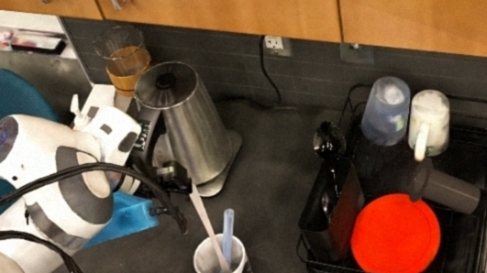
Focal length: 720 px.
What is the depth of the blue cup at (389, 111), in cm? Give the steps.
Physical span ≈ 8.0 cm
Opposite edges: (366, 105), (407, 116)
Apparent span = √((407 − 366)² + (116 − 105)²) = 42 px
Depth = focal length × physical span / apparent span = 720 × 8.0 / 42 = 137.1 cm
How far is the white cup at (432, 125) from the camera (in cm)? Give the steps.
Physical span ≈ 7.5 cm
Opposite edges: (409, 125), (449, 125)
Apparent span = 449 − 409 = 40 px
Depth = focal length × physical span / apparent span = 720 × 7.5 / 40 = 135.0 cm
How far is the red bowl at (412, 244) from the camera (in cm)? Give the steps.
Physical span ≈ 15.5 cm
Opposite edges: (354, 226), (439, 243)
Apparent span = √((439 − 354)² + (243 − 226)²) = 87 px
Depth = focal length × physical span / apparent span = 720 × 15.5 / 87 = 128.3 cm
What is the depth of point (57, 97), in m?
2.045
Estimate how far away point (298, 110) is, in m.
1.547
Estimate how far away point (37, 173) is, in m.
0.858
